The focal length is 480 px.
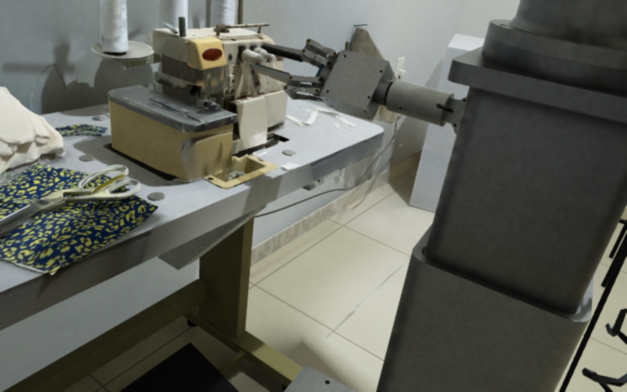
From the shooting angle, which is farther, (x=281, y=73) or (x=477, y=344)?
(x=281, y=73)

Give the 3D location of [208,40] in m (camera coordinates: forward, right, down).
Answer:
(0.775, -0.168, -0.249)

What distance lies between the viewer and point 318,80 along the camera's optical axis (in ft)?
2.442

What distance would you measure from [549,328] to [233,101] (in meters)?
0.638

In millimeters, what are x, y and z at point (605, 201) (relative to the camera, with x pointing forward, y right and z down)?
(323, 195, 4)

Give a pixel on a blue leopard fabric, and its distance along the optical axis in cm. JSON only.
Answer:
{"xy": [64, 131], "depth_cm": 88.9}

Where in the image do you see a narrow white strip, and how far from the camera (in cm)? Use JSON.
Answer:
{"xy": [315, 112], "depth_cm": 119.3}

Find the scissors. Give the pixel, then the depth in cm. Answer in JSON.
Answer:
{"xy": [19, 216], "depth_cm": 59.8}

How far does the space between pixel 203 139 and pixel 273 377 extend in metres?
0.839

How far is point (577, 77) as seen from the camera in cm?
30.2

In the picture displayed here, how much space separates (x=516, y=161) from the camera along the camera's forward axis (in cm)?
34.3

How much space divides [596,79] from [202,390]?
3.940ft

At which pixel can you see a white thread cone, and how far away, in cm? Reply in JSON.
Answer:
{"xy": [108, 34], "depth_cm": 93.5}

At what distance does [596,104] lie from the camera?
0.296 m

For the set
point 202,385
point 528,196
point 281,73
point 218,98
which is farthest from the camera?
point 202,385

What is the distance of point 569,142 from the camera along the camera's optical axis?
0.322m

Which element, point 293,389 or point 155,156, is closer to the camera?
point 155,156

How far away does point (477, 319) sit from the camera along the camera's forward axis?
0.391 metres

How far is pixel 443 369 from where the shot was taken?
0.425 metres

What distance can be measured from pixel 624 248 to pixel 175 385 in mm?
1120

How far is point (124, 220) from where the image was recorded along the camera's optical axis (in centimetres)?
64.4
